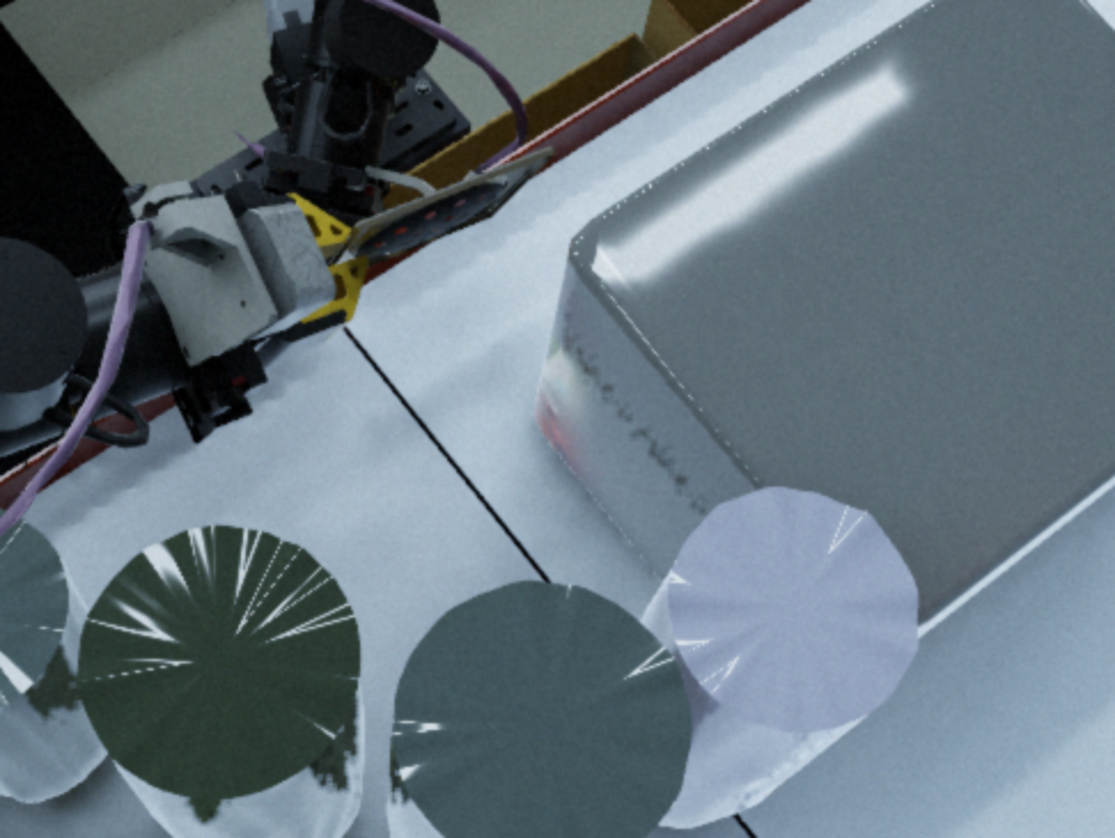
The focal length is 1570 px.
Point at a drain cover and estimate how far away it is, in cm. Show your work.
Position in the image: (411, 219)
Endpoints: (330, 257), (534, 175)
Size in the image = √((534 − 330)² + (257 − 175)²) = 220 px
True size ≈ 10.4 cm
Depth = focal length × true size ÷ size in the image = 1570 × 10.4 ÷ 220 = 74.2 cm
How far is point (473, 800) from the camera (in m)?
0.51
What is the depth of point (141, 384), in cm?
65.4
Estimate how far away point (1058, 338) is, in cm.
65.3
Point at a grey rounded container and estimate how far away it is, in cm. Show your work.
Position in the image: (1024, 359)
Endpoints: (754, 113), (1071, 518)
Size in the image = √((1071 − 754)² + (518 − 113)²) = 514 px
True size ≈ 21.6 cm
Depth = focal length × true size ÷ size in the image = 1570 × 21.6 ÷ 514 = 66.0 cm
